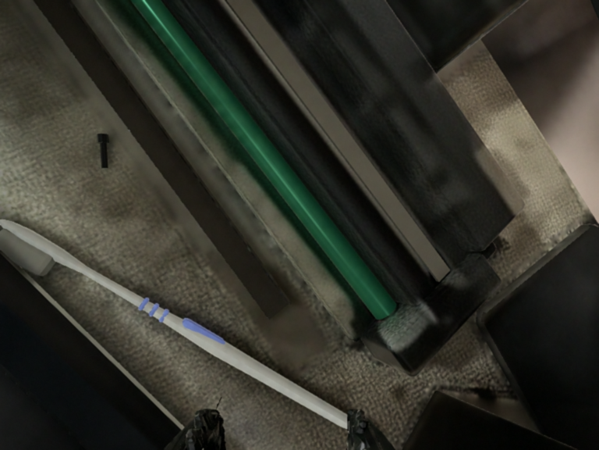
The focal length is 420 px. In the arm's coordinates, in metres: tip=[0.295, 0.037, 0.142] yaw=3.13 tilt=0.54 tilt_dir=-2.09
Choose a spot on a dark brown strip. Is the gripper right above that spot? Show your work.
Dark brown strip: at (237, 262)
Where the gripper would land: (224, 353)
Gap right in the picture: about 0.006 m
Gap up in the picture: about 0.040 m
Picture right, in the arm's axes = (cos(yaw), sin(yaw)) = (cos(3.13), sin(3.13)) = (-1.000, 0.012)
Picture up, in the arm's axes = (-sin(yaw), cos(yaw)) = (-0.012, -1.000)
Move = gap right * picture right + gap up * picture up = 0.006 * (-1.000, 0.012) + 0.040 * (-0.012, -1.000) = (-0.006, -0.040) m
Target = tip + move = (0.295, 0.037) + (-0.006, -0.040) = (0.289, -0.003) m
Length of the move = sqrt((-0.006)^2 + (-0.040)^2) = 0.040 m
Lined up (within 0.02 m)? 0.040 >= 0.02, so no
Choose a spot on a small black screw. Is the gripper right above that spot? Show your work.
Small black screw: at (104, 155)
Where the gripper would land: (224, 353)
Gap right in the picture: about -0.058 m
Gap up in the picture: about 0.084 m
Picture right, in the arm's axes = (cos(yaw), sin(yaw)) = (cos(3.13), sin(3.13)) = (-1.000, 0.012)
Picture up, in the arm's axes = (-sin(yaw), cos(yaw)) = (-0.012, -1.000)
Move = gap right * picture right + gap up * picture up = -0.058 * (-1.000, 0.012) + 0.084 * (-0.012, -1.000) = (0.057, -0.085) m
Target = tip + move = (0.295, 0.037) + (0.057, -0.085) = (0.352, -0.048) m
Length of the move = sqrt(0.057^2 + (-0.085)^2) = 0.102 m
Lined up (within 0.02 m)? 0.102 >= 0.02, so no
